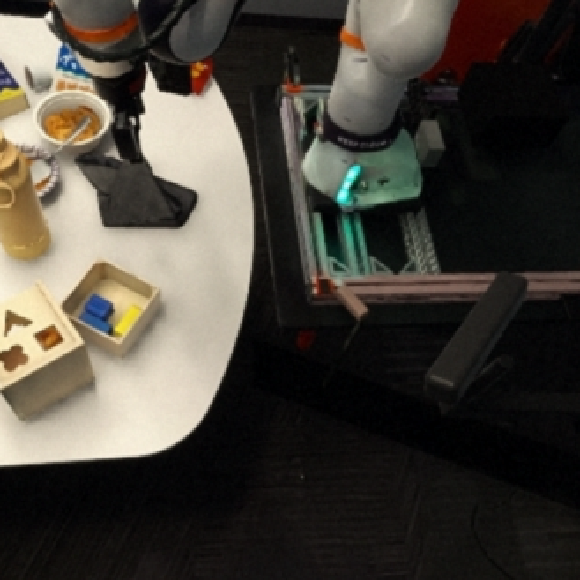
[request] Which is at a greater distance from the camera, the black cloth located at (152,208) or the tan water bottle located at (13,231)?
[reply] The black cloth is more distant.
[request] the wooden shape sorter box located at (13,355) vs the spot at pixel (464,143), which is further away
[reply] The spot at pixel (464,143).
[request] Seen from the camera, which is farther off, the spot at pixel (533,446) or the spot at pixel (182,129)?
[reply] the spot at pixel (533,446)
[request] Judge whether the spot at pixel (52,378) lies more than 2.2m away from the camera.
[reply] no
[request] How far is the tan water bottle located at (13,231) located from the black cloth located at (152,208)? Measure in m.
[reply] Best guess: 0.27m.
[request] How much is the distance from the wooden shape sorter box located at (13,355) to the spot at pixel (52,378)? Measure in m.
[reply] Roughly 0.13m in a straight line.
